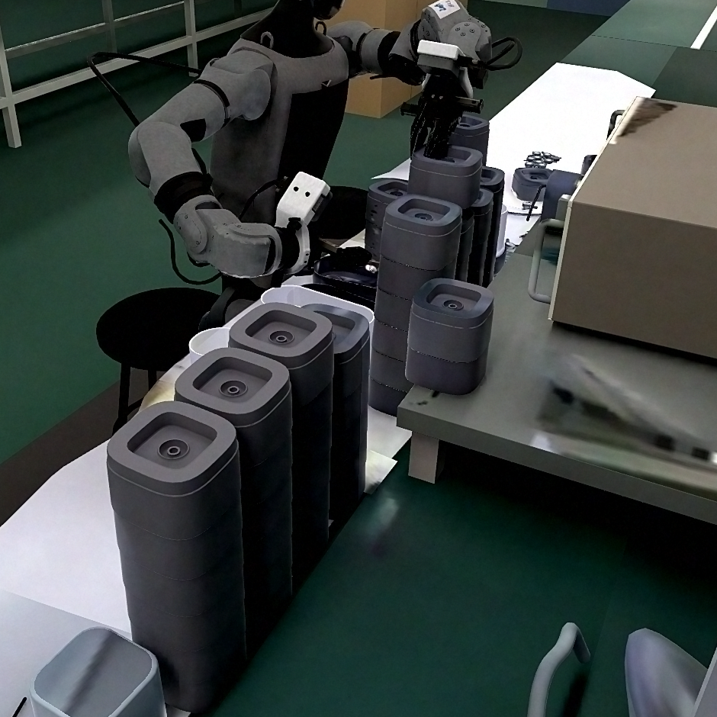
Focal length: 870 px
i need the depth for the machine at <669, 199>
942 mm.

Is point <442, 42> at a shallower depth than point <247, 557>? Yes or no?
No.

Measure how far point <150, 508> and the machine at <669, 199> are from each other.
659 mm.

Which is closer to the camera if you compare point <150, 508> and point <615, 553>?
Point <150, 508>.

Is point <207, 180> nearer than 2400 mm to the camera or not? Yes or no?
Yes.

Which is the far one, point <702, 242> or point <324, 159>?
Point <324, 159>.

